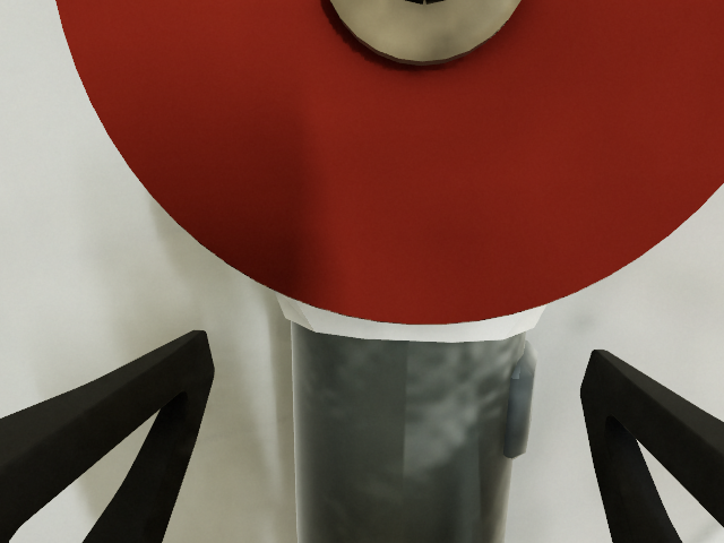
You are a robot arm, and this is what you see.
The scene depth at point (402,14) is 6.1 cm.
Point (519,281) lies at roughly 7.0 cm from the camera.
The distance from the camera to point (645,146) is 6.4 cm.
Measured point to point, point (402,14) and point (191,95) are 3.0 cm apart.
Measured from the camera, point (188,85) is 6.7 cm away.
